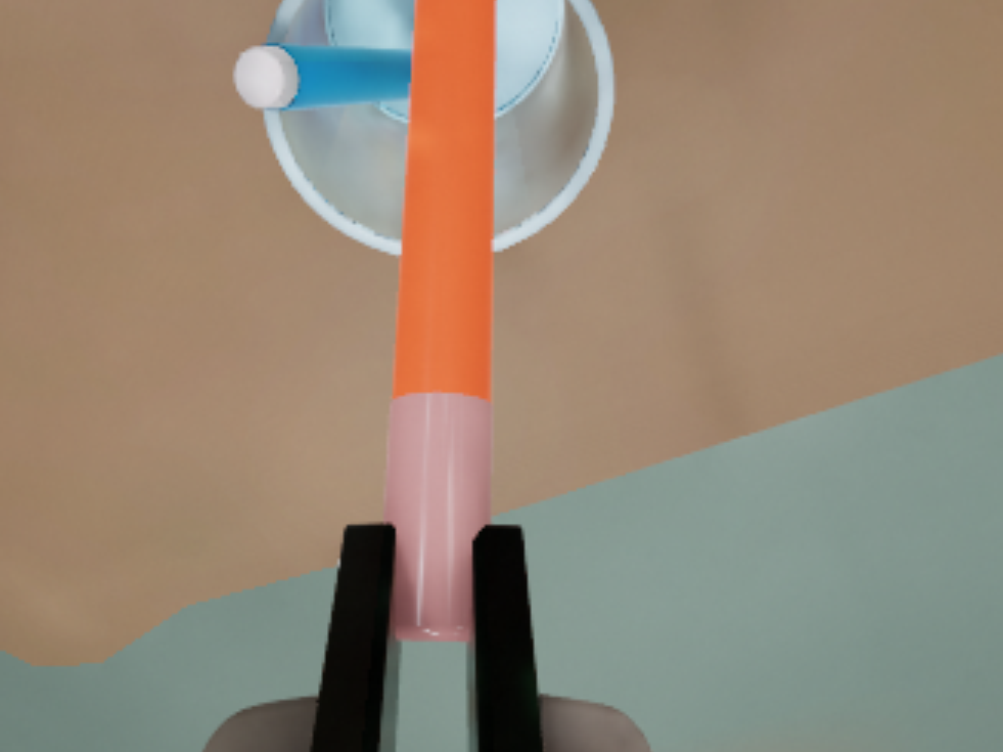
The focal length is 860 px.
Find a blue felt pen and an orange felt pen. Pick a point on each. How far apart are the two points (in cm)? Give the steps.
Blue felt pen: at (271, 84), depth ~ 19.0 cm
Orange felt pen: at (430, 557), depth ~ 11.0 cm
Offset in the image plane ~ 9.1 cm
Depth offset = 19.0 - 11.0 = 8.0 cm
Total distance = sqrt(offset in the image plane**2 + depth offset**2) = sqrt(9.1**2 + 8.0**2) = 12.1 cm
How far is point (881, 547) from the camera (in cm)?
149.1
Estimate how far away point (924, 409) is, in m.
1.322
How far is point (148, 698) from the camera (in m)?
1.748
